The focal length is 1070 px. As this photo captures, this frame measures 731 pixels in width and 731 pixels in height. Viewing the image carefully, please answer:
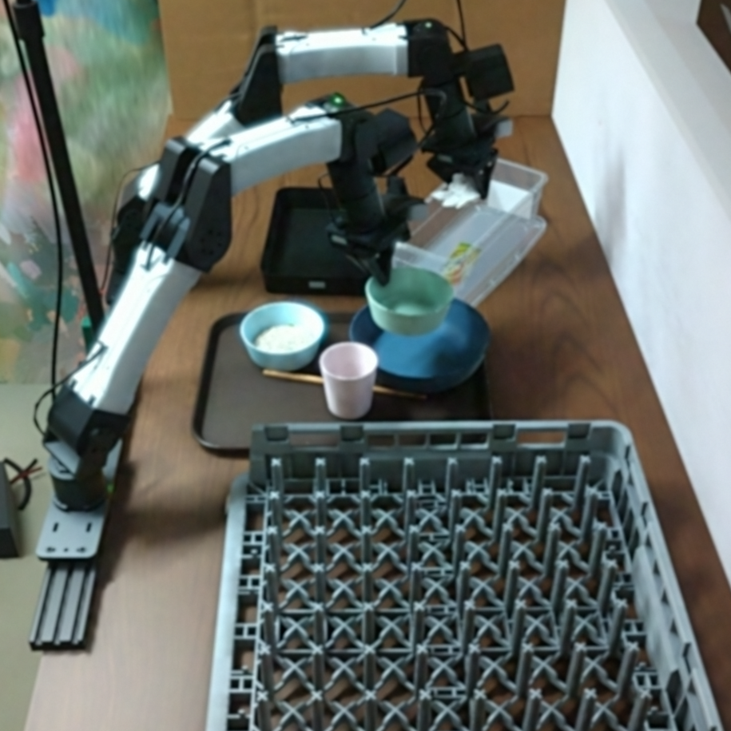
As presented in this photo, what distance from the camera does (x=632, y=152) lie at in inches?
63.76

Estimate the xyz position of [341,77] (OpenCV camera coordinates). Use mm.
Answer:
(-48, -571, 2115)

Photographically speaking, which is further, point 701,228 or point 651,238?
point 651,238

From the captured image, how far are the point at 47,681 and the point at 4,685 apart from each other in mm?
965

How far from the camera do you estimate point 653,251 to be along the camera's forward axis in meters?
1.532

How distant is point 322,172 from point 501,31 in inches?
17.58

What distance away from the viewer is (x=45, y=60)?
47.96 inches

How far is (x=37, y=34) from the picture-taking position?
119.3 centimetres

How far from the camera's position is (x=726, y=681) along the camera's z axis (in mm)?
1174

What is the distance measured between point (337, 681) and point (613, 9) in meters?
1.138

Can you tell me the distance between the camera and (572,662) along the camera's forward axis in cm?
111.5

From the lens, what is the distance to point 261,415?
1487 mm

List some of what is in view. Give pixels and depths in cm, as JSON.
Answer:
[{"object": "pale pink cup", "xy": [341, 364], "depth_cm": 149.0}, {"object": "light green bowl", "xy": [404, 302], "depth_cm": 152.0}, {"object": "light blue bowl", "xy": [302, 315], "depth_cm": 160.7}]

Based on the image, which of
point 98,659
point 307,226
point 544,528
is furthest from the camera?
point 307,226

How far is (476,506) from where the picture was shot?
136.4 centimetres

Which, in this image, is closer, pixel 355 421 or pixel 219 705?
pixel 219 705

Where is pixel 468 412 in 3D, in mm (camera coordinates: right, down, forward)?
(142, 65, 1491)

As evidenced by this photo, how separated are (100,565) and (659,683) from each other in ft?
2.124
